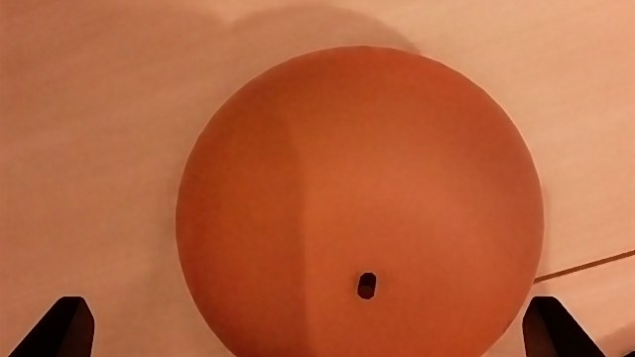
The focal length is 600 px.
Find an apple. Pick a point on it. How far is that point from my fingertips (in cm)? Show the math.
Where the fingertips would meet: at (308, 309), depth ≈ 11.9 cm
Apple: at (280, 262), depth ≈ 9.5 cm
Ahead = object depth - fingertip depth = 9.5 - 11.9 = -2.4 cm
Right of the fingertips ≈ -0.4 cm
Down from the fingertips ≈ -1.3 cm
Straight-line distance = sqrt(ahead^2 + right^2 + down^2) = sqrt((-2.4)^2 + (-0.4)^2 + (-1.3)^2) = 2.8 cm
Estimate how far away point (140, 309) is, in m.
0.171
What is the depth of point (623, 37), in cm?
14.8
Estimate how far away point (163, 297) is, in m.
0.170
